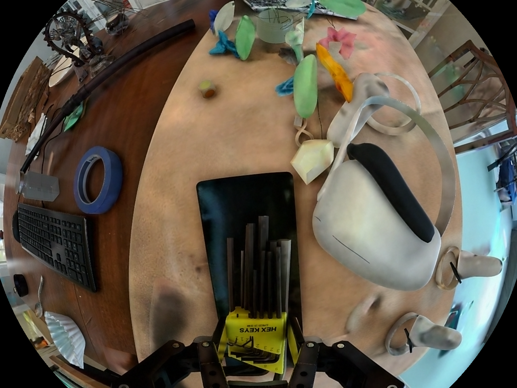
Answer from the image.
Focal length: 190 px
Determine the lateral and vertical displacement of the end effector required to align it with the blue tape roll at (87,161) in the end effector's frame.
[A] left: 289 mm, up: 174 mm
[B] right: 289 mm, down: 174 mm
[C] right: 289 mm, up: 174 mm
[D] left: 289 mm, down: 174 mm
A

Determine the lateral and vertical displacement of the end effector required to align it with the black keyboard at (66,231) in the end effector's frame.
[A] right: 349 mm, down: 50 mm
[B] right: 349 mm, up: 50 mm
[C] left: 349 mm, down: 50 mm
[D] left: 349 mm, up: 50 mm
D

How far is it, along the gripper's heading, from the fingertips to the blue tape roll at (87,161)?
[A] 129 mm
[B] 24 mm
[C] 74 mm
[D] 42 mm
C

